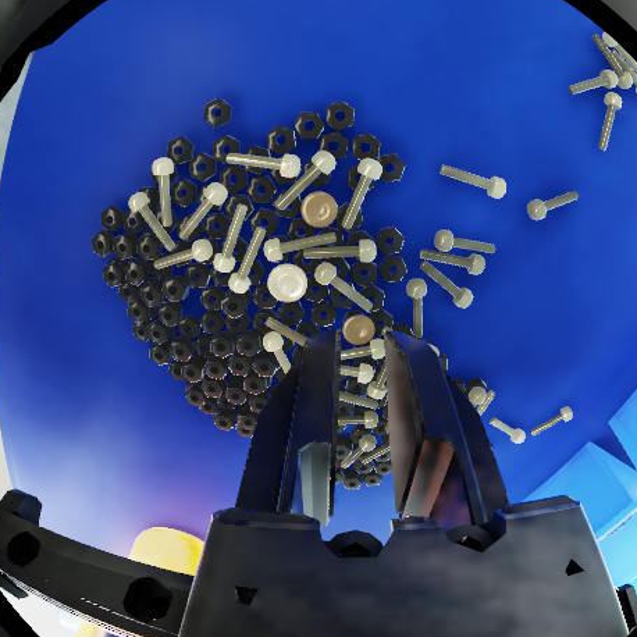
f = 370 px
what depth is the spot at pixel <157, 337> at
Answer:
Approx. 116 mm.
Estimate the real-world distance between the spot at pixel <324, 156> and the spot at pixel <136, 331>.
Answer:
Approx. 86 mm.
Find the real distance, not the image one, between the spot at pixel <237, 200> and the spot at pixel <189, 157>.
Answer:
Approx. 19 mm.
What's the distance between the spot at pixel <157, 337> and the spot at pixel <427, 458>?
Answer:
Approx. 94 mm.
